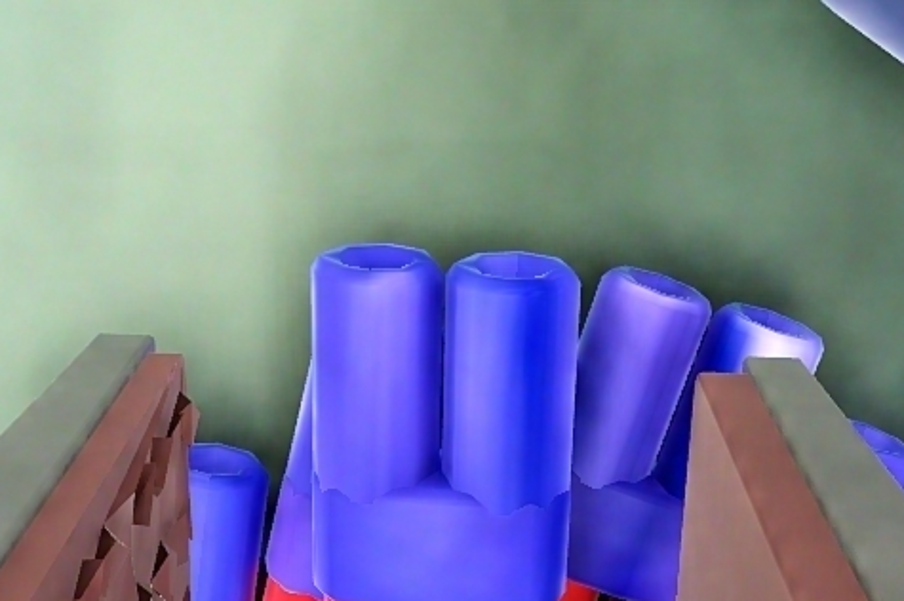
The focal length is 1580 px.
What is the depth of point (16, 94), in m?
0.12
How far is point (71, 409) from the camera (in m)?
0.08
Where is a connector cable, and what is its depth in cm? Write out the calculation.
Position in the image: (383, 497)
Edge pixels: (312, 532), (569, 532)
Span in the image = 569 − 312 = 257 px
Real span ≈ 1.8 cm
Depth = focal length × real span ÷ span in the image = 1580 × 1.8 ÷ 257 = 11.1 cm
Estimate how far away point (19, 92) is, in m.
0.12
